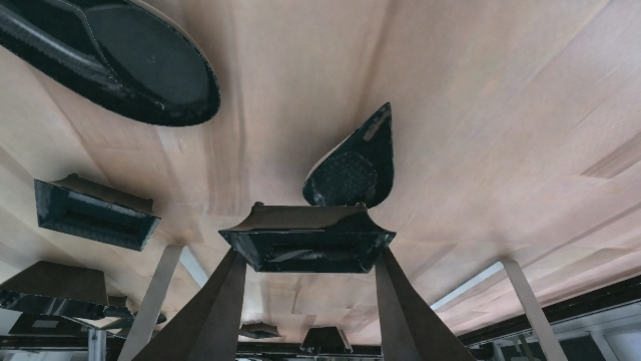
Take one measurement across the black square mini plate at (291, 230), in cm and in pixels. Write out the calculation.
True span ≈ 6.2 cm
Edge pixels: (222, 236), (393, 238)
Span in pixels = √((393 − 222)² + (238 − 236)²) = 171 px
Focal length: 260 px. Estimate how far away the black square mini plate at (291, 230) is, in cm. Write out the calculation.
Distance from the camera = focal length × true span ÷ span in pixels = 260 × 6.2 ÷ 171 = 9.4 cm
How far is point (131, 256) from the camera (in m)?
0.24
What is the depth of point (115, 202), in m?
0.15
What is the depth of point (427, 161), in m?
0.15
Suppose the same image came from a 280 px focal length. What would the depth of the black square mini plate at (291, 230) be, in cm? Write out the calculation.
Distance from the camera = focal length × true span ÷ span in pixels = 280 × 6.2 ÷ 171 = 10.2 cm
